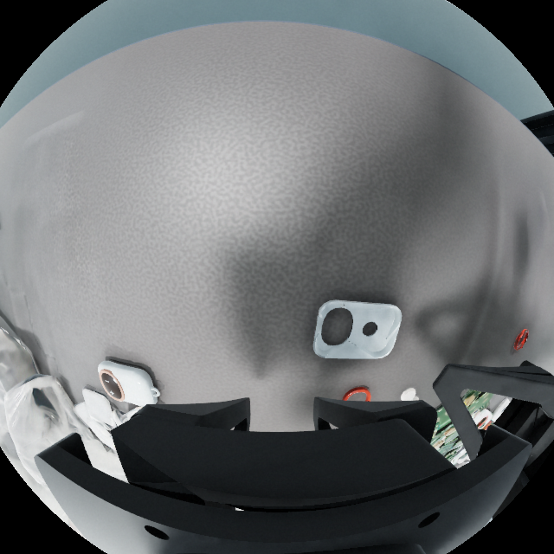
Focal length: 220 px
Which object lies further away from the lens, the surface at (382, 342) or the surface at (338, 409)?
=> The surface at (382, 342).
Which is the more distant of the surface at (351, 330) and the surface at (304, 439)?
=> The surface at (351, 330).
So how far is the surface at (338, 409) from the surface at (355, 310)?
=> 65 millimetres.
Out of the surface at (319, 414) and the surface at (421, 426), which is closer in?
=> The surface at (421, 426).
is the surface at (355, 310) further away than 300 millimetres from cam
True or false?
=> False.
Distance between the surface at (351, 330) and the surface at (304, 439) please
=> 97 millimetres.
